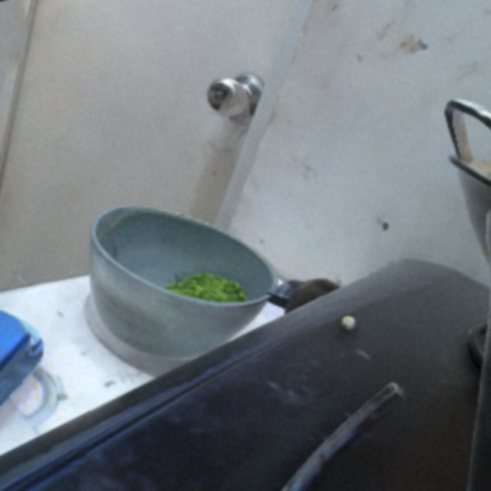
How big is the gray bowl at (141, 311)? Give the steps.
Physical size ≈ 13.6 cm
Opposite edges: (89, 258), (258, 315)
Size in the image = √((258 − 89)² + (315 − 258)²) = 178 px
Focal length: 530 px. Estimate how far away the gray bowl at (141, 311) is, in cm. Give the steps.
Depth = focal length × physical size / size in the image = 530 × 13.6 / 178 = 40.5 cm
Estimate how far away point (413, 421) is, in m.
0.238
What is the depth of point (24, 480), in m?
0.148
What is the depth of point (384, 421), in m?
0.230
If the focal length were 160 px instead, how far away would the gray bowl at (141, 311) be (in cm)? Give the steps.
Depth = focal length × physical size / size in the image = 160 × 13.6 / 178 = 12.2 cm
